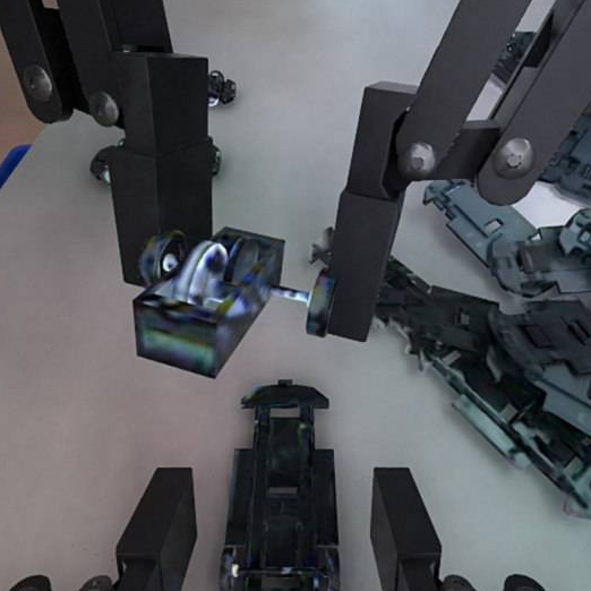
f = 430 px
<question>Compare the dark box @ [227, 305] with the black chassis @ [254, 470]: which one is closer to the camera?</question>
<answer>the dark box</answer>
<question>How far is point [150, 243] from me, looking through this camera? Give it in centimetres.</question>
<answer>I'd estimate 6.2 cm.</answer>
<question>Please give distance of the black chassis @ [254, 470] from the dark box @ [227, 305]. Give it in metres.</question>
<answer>Somewhere around 0.088 m.</answer>
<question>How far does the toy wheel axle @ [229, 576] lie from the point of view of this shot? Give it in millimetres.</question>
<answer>Somewhere near 103 mm.</answer>
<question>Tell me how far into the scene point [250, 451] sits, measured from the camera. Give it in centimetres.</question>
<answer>Its depth is about 12.8 cm.</answer>
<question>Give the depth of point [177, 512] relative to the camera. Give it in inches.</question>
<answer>Point [177, 512] sits about 3.1 in away.</answer>
